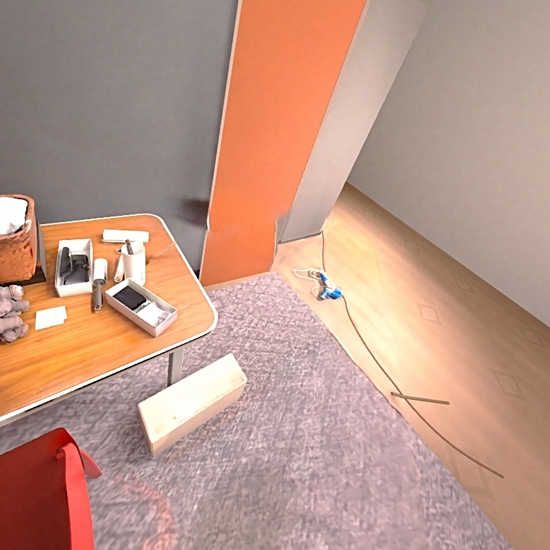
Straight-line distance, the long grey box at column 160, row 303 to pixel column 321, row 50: 133.3 centimeters.
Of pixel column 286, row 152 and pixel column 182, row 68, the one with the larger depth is pixel column 286, row 152.
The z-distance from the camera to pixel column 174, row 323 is 94.9 centimeters.
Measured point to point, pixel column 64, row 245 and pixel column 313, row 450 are 149.5 centimeters apart.
